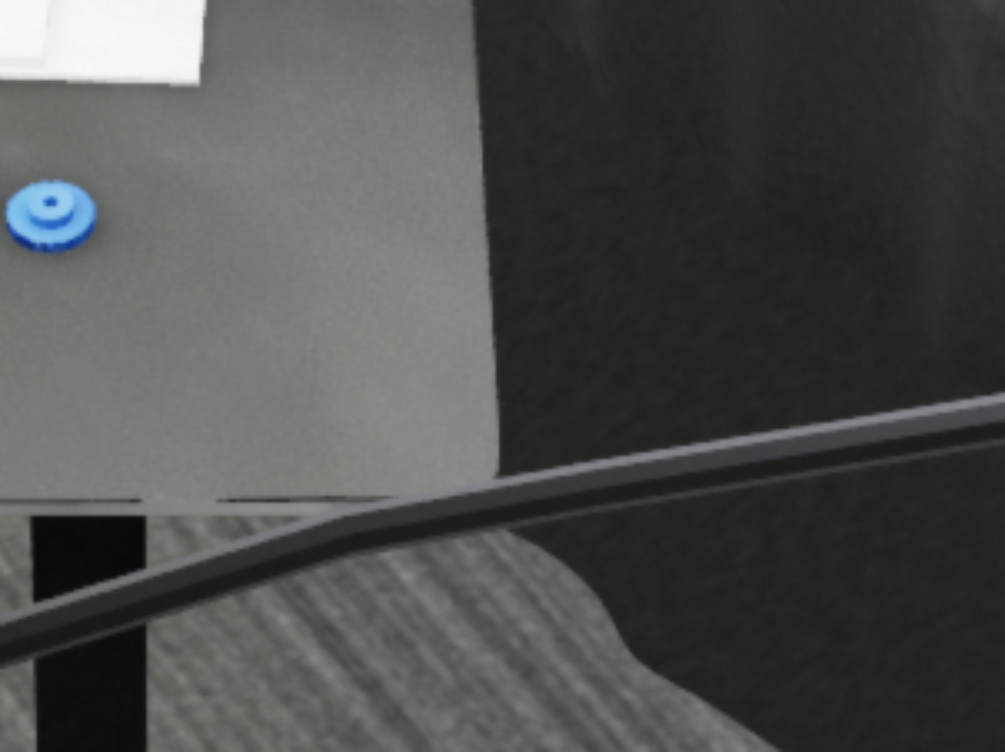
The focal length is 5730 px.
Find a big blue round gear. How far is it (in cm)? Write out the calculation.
Pixel: (71, 207)
Edge pixels: (7, 216), (95, 216)
Span in the image = 95 − 7 = 88 px
Real span ≈ 6.2 cm
Distance from the camera = focal length × real span ÷ span in the image = 5730 × 6.2 ÷ 88 = 403.7 cm
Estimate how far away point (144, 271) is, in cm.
400.1
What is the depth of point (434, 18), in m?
4.21
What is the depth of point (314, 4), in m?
4.21
